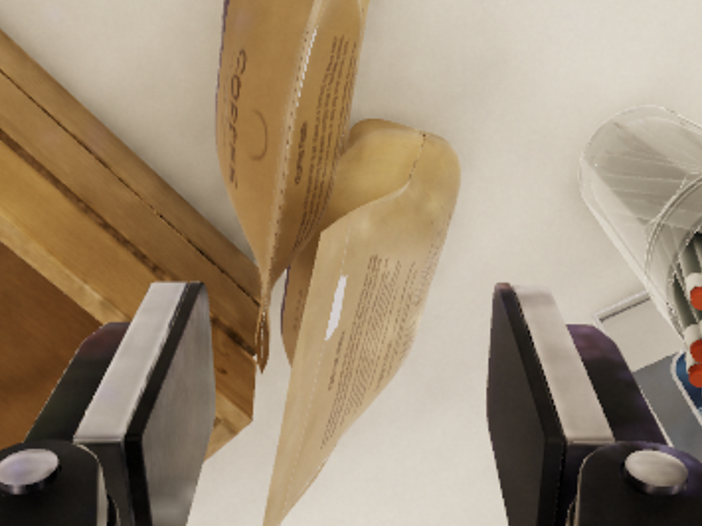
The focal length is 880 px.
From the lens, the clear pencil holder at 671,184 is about 35.1 cm away.
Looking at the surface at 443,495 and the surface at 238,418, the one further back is the surface at 443,495.
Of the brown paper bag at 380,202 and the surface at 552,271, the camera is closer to the brown paper bag at 380,202.
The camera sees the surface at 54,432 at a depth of 9.0 cm.
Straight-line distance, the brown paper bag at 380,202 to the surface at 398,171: 5.8 cm.
